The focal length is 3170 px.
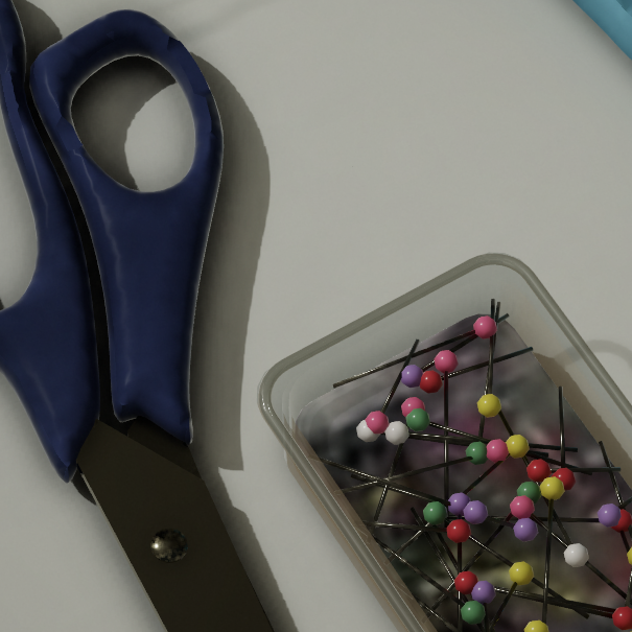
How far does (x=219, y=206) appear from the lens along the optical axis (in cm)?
55.6

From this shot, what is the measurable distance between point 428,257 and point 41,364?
0.237ft

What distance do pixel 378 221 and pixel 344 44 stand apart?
0.037 meters

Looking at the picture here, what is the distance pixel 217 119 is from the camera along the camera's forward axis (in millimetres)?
554

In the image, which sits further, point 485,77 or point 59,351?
point 485,77

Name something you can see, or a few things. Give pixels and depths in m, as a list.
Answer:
- navy handled scissors [214, 592]: 0.514 m

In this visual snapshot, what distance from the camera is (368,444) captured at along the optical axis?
524 millimetres

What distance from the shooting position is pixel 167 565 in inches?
20.29

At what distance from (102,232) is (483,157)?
0.233ft

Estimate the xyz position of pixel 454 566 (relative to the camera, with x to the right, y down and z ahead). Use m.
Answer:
(0.022, 0.041, 0.514)

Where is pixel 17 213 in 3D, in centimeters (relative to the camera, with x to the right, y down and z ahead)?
(-5.2, -1.8, 55.4)

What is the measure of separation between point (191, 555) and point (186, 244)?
0.056 m

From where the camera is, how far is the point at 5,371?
530 millimetres

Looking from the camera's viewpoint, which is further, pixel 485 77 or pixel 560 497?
pixel 485 77

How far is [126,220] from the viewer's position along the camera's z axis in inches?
21.26

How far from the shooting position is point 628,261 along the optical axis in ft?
1.816

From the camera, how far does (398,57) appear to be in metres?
0.572
